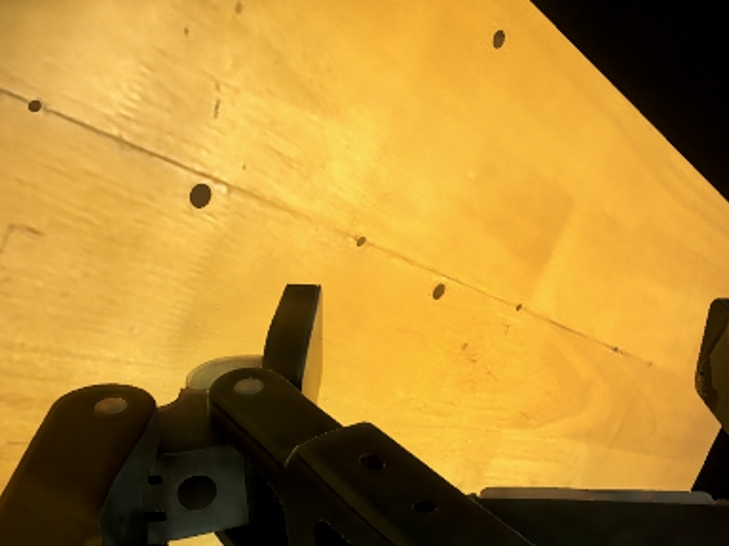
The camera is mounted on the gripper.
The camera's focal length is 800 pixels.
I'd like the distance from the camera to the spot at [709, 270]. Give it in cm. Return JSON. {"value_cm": 64.7}
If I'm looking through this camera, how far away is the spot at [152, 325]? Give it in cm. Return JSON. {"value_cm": 31.2}
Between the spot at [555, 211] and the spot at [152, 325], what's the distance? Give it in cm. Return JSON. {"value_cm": 25.7}
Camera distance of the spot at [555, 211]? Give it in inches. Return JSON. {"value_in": 18.5}
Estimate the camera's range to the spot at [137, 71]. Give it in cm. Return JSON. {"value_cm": 27.3}
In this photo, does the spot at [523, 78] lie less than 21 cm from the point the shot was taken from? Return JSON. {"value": false}
